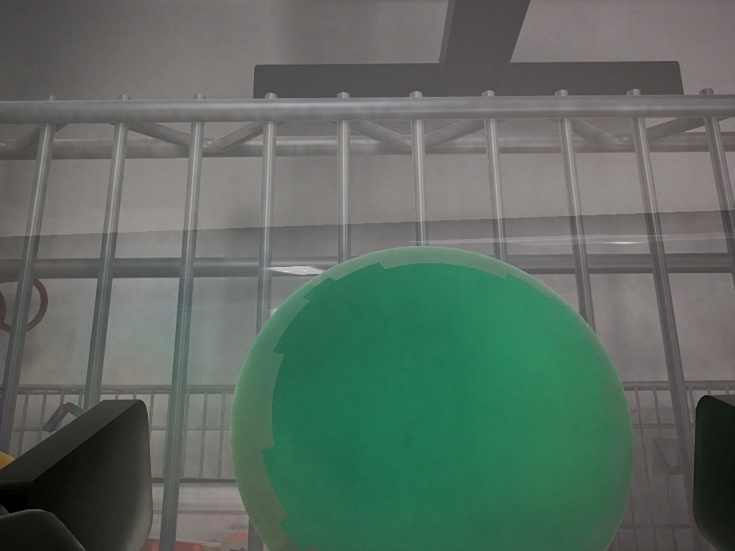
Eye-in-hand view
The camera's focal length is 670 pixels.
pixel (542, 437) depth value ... 87 mm
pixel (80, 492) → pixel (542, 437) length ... 58 mm
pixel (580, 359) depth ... 96 mm
